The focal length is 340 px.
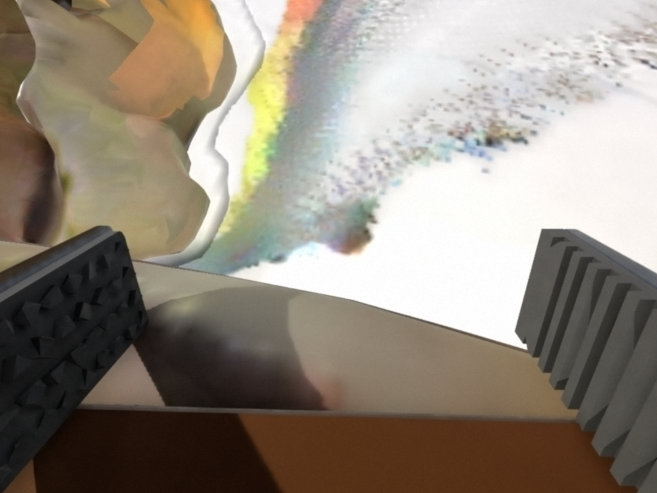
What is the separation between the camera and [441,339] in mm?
87

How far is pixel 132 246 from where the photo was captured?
0.217 meters

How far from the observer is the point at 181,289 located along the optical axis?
0.281ft

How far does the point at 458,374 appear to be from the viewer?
3.18 inches

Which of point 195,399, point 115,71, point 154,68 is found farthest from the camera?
point 154,68

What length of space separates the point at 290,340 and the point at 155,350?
2.9 centimetres

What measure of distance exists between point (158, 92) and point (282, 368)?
26.4cm

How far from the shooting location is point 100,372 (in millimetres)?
62

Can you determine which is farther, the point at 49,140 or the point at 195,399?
the point at 49,140

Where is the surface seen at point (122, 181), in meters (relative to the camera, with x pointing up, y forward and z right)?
(0.040, 0.215, -0.126)

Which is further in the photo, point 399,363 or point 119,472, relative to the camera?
point 399,363

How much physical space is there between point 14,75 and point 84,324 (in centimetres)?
26.6

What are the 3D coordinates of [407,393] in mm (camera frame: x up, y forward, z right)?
(-33, 74, 18)

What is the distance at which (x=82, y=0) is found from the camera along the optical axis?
0.742 ft

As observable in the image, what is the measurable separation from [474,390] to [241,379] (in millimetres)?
54

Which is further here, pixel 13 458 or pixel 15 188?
pixel 15 188

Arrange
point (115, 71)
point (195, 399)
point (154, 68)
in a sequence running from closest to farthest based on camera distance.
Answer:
point (195, 399), point (115, 71), point (154, 68)

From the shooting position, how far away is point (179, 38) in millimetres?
270

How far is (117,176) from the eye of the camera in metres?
0.214

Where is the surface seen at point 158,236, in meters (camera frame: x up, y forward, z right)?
(0.006, 0.222, -0.108)

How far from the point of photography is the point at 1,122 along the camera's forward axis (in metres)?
0.218

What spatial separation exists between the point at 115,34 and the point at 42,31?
0.040m
